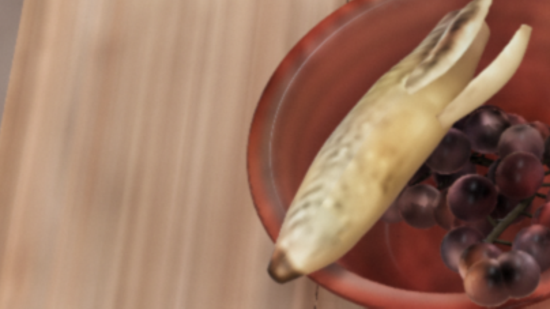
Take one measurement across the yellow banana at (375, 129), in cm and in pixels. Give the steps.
True size ≈ 3.4 cm
Opposite edges: (352, 108), (417, 168)
Apparent size = sqrt((417 - 352)^2 + (168 - 108)^2) = 88 px
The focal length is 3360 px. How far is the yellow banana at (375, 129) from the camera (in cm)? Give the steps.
Depth = focal length * true size / apparent size = 3360 * 3.4 / 88 = 129.8 cm
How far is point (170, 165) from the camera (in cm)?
136.4
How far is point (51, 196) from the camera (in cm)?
136.4
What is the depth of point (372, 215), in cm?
123.3
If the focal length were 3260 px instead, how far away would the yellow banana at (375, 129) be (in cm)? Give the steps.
Depth = focal length * true size / apparent size = 3260 * 3.4 / 88 = 126.0 cm
